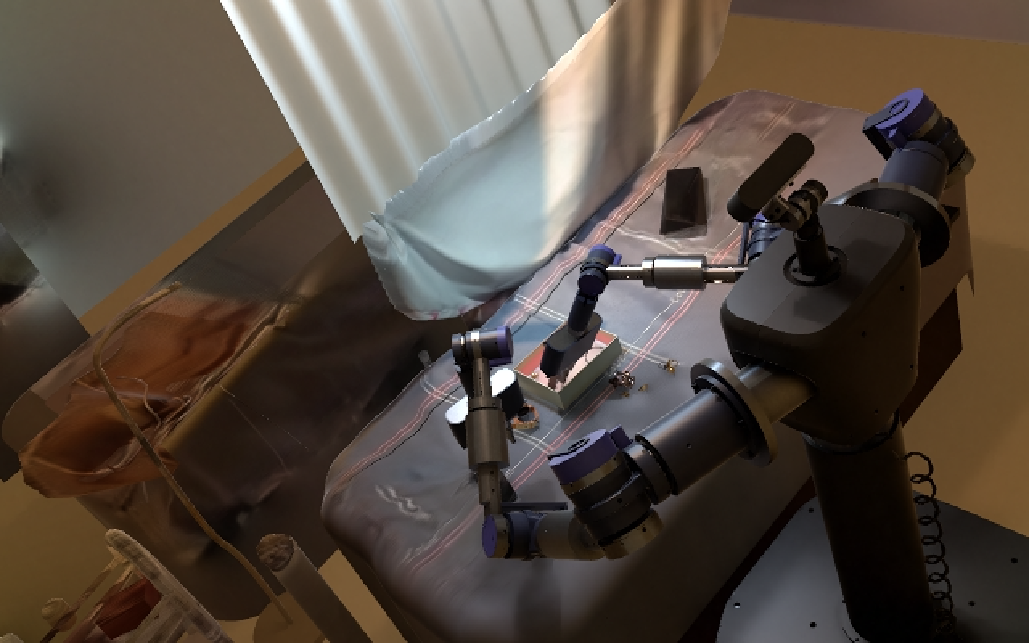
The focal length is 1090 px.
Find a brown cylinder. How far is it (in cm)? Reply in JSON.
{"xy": [325, 618], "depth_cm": 254.6}
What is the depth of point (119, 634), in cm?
236.8
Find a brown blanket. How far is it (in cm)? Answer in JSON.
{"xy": [169, 357], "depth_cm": 310.7}
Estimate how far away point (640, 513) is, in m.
1.478
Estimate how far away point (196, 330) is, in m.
3.195
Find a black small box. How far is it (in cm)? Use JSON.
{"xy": [679, 217], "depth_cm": 266.8}
